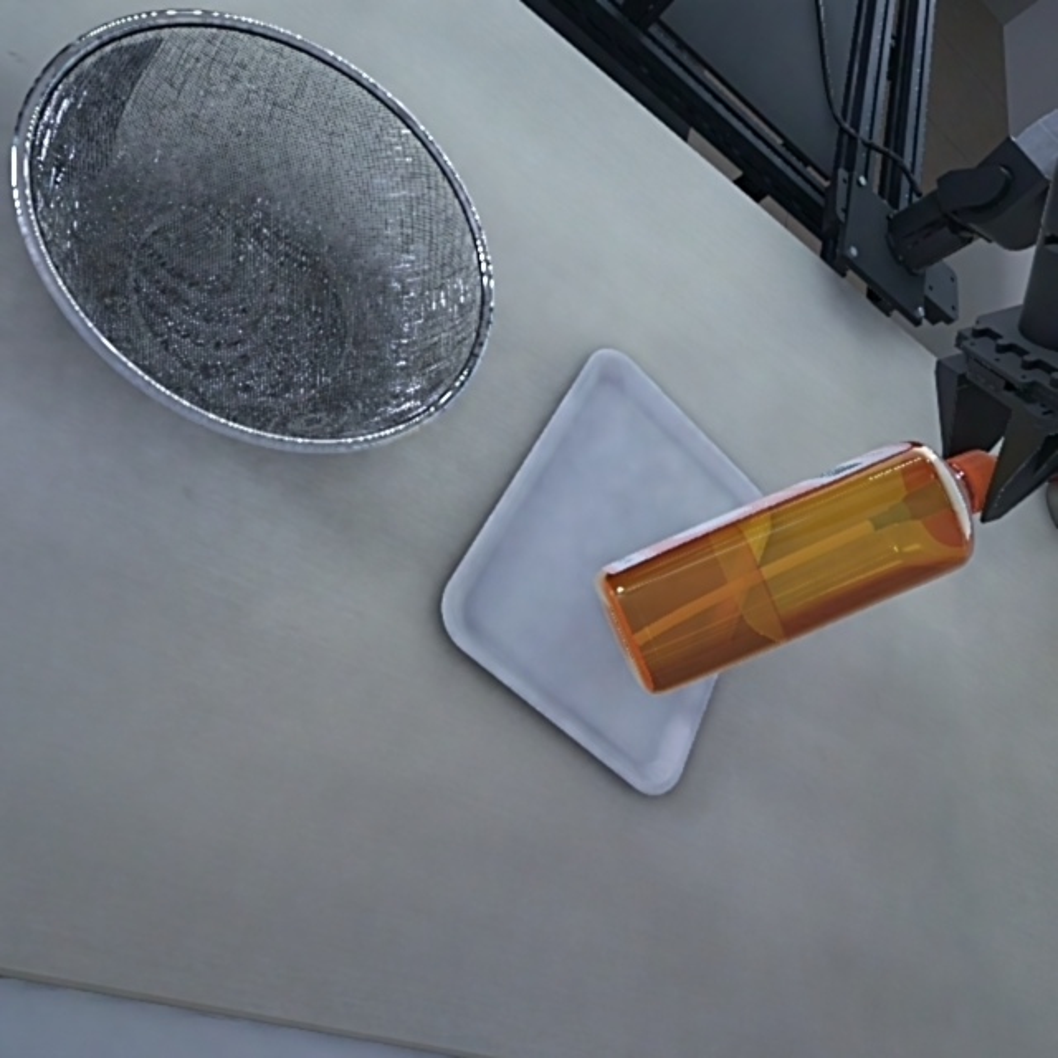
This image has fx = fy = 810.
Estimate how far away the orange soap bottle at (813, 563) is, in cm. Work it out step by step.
True size ≈ 7.8 cm
Edge pixels: (782, 491), (838, 621)
Size in the image = √((838 − 782)² + (621 − 491)²) = 142 px
Distance = focal length × true size / size in the image = 810 × 7.8 / 142 = 44.5 cm
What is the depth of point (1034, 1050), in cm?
64.6
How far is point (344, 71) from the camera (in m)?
0.416
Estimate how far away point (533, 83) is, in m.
0.619
